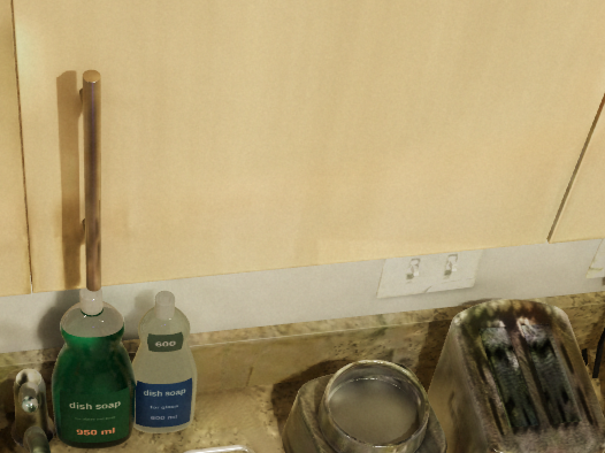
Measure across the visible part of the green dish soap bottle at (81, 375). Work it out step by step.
Real size: about 9.5 cm
Edges: (52, 375), (134, 375)
Size in the image = 134 - 52 = 82 px
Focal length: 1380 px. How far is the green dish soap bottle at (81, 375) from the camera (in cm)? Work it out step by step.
Distance = focal length * real size / size in the image = 1380 * 9.5 / 82 = 159.9 cm
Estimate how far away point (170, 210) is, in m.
1.02
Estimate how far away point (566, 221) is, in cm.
110.3
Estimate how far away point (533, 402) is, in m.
1.56
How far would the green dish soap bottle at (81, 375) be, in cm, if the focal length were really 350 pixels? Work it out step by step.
Distance = focal length * real size / size in the image = 350 * 9.5 / 82 = 40.5 cm
